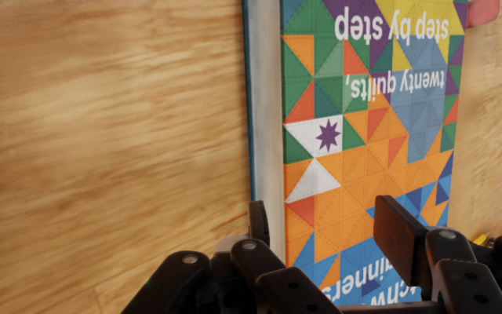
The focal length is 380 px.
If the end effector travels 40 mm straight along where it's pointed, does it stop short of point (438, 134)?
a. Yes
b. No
a. Yes
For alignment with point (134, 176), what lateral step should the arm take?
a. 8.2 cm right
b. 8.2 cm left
b. 8.2 cm left
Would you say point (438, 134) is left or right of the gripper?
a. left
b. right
b. right
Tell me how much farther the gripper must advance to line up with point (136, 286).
0.6 cm
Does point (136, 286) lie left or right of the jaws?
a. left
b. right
a. left
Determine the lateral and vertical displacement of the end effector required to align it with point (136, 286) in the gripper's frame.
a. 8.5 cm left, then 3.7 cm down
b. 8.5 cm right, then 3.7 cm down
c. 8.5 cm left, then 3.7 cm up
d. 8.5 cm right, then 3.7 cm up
a. 8.5 cm left, then 3.7 cm down
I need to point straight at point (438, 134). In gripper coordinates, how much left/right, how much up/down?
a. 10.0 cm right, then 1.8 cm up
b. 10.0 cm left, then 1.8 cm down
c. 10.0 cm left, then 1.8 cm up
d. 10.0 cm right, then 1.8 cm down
a. 10.0 cm right, then 1.8 cm up
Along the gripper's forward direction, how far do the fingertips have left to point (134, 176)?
1.0 cm
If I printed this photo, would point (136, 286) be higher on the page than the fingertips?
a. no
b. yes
a. no
